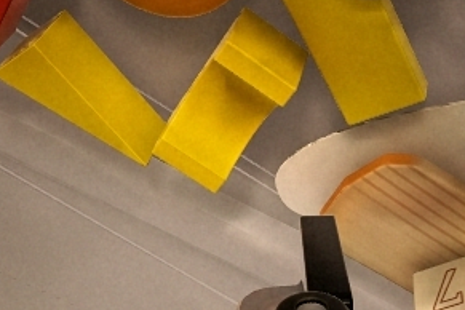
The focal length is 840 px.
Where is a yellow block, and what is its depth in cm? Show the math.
Location: (221, 88)
Opposite edges: (185, 175), (280, 32)
Apparent span = √((280 - 185)² + (175 - 32)²) = 172 px
Physical span ≈ 6.5 cm
Distance from the camera = focal length · physical span / apparent span = 840 · 6.5 / 172 = 31.7 cm
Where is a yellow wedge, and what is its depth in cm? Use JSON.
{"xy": [59, 50], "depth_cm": 30.8}
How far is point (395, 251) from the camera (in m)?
0.360
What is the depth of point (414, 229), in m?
0.350
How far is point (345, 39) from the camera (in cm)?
29.5
